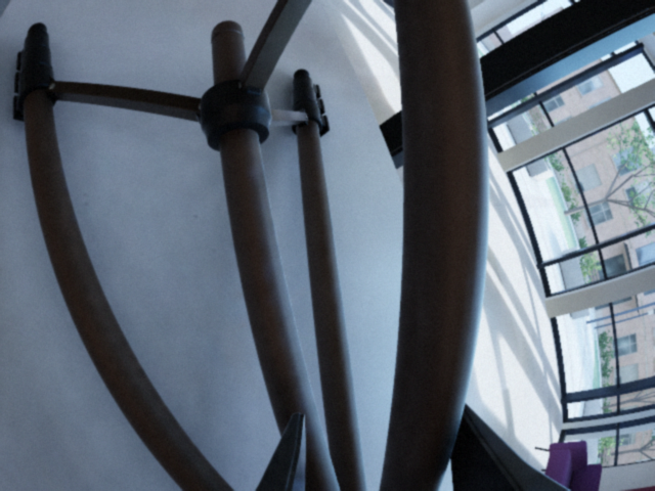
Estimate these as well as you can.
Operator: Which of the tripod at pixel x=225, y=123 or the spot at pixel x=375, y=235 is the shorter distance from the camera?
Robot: the tripod at pixel x=225, y=123
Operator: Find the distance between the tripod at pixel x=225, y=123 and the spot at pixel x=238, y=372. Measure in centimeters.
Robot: approx. 13.7 cm
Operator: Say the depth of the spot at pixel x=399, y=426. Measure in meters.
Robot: approx. 0.063 m
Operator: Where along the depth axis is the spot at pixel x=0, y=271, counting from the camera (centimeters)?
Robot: approx. 9.3 cm
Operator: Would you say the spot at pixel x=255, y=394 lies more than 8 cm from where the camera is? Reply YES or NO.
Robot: YES
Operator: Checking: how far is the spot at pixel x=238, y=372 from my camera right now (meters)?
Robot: approx. 0.167 m
